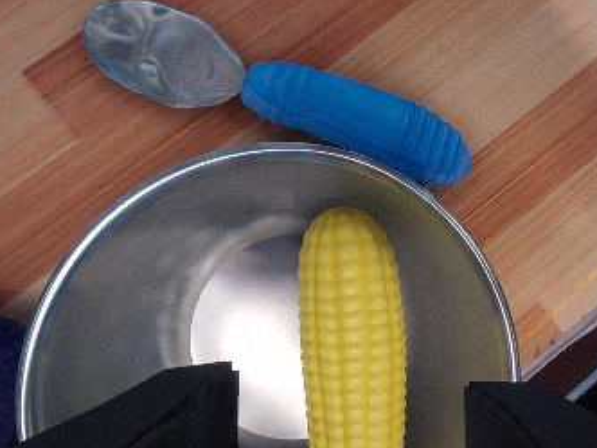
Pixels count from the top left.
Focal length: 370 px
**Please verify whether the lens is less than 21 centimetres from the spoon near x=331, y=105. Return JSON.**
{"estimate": true}

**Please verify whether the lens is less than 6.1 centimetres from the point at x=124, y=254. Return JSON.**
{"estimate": false}

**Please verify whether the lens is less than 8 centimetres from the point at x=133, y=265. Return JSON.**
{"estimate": false}

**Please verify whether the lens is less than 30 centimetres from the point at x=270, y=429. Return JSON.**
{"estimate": true}

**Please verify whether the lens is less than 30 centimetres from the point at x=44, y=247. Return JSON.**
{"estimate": true}

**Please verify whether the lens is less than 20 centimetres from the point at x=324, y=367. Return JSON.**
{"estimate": true}

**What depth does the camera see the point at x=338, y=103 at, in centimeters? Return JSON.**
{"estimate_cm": 11.6}

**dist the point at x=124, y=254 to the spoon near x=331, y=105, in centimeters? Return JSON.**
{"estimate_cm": 7.2}

